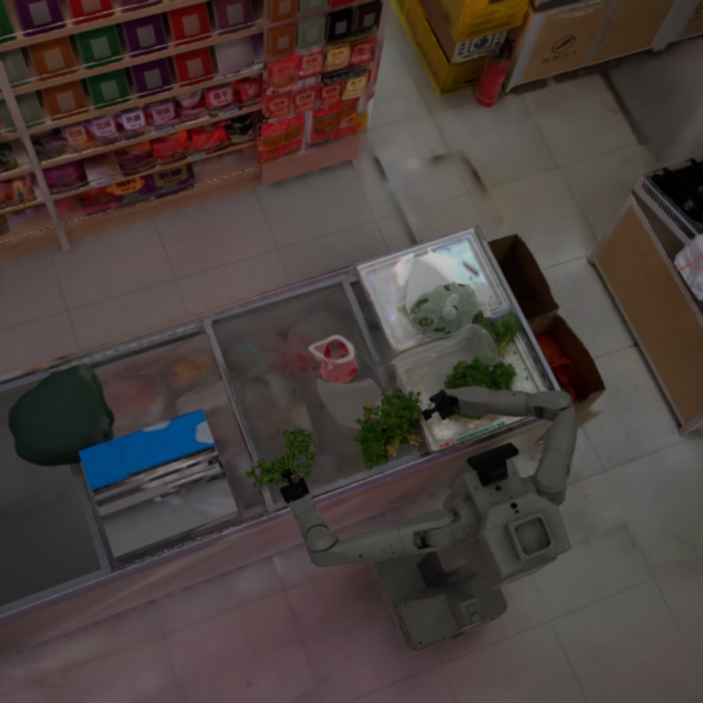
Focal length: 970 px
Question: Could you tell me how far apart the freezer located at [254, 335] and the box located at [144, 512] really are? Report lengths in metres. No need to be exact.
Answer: 0.9

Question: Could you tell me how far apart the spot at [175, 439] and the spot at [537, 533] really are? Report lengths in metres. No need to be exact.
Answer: 1.6

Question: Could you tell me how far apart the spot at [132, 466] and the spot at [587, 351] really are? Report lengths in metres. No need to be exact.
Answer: 2.2

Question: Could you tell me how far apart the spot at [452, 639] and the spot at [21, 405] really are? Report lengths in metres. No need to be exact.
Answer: 2.2

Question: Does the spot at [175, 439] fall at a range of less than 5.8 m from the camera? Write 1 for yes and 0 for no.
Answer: 1

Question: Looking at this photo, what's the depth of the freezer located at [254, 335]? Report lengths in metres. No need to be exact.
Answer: 4.4

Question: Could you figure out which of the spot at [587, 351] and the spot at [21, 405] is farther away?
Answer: spot at [587, 351]

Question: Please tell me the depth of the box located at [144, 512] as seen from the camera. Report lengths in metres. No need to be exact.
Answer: 3.9

